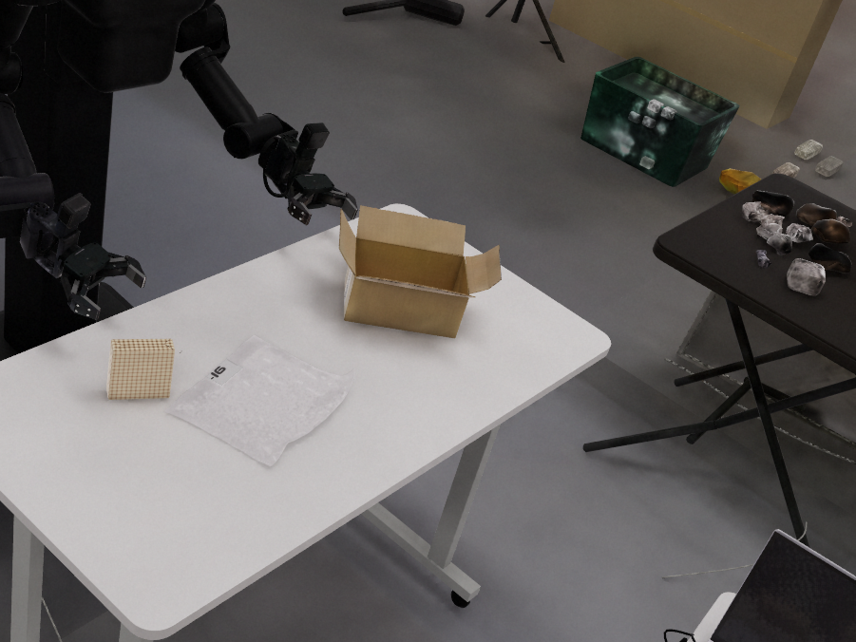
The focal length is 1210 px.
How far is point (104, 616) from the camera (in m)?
2.625
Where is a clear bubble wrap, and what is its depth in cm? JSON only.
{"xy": [264, 408], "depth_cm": 203.7}
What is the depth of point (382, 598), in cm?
282.3
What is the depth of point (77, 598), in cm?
264.9
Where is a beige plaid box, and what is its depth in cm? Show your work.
Pixel: (144, 361)
Edges: (108, 369), (172, 369)
Size in pixels = 172 − 108 = 64 px
True size ≈ 10.3 cm
Depth = focal length × true size / size in pixels = 1210 × 10.3 / 64 = 194.7 cm
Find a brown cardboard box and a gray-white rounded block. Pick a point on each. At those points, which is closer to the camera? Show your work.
Brown cardboard box: pixel (425, 259), depth ≈ 235.8 cm
Gray-white rounded block: pixel (808, 283), depth ≈ 281.8 cm
Comparison: 235.8 < 281.8
Answer: brown cardboard box
